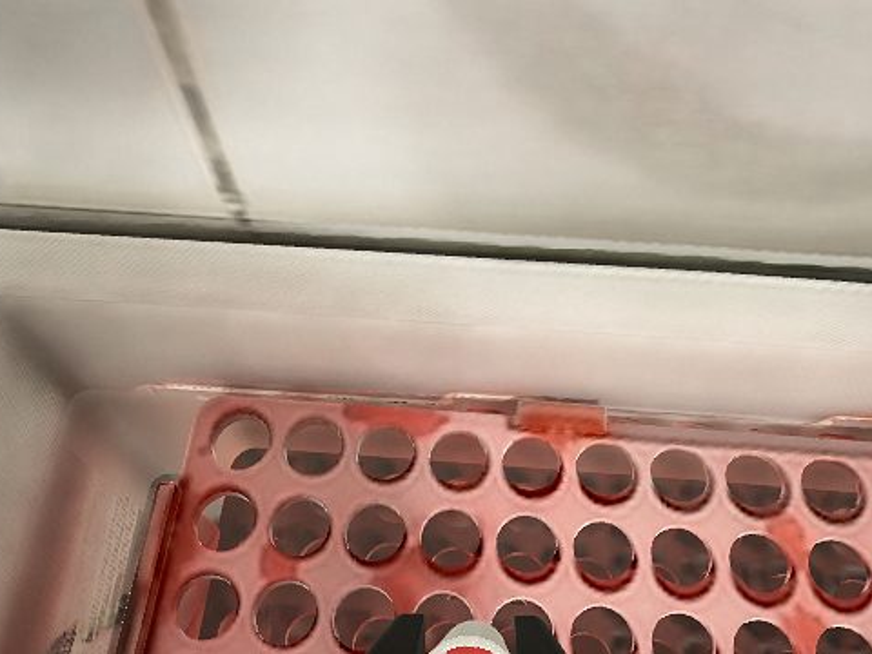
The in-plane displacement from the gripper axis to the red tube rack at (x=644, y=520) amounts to 35 mm to the right and 34 mm down.
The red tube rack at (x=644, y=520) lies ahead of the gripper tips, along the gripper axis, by 81 mm.
